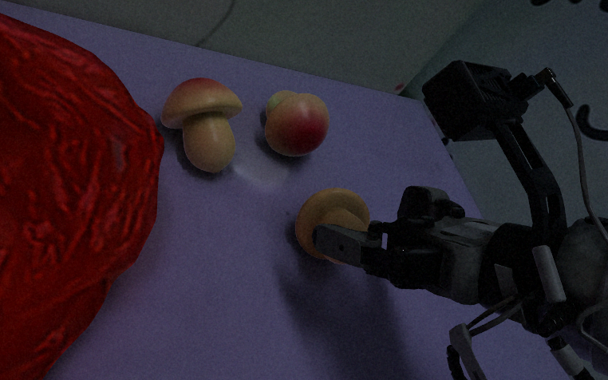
the mushroom near column 215, row 145 observed depth: 35.0 cm.
sensor-to-point column 531, row 258 distance: 23.2 cm.
sensor-to-point column 18, row 91 distance: 26.9 cm.
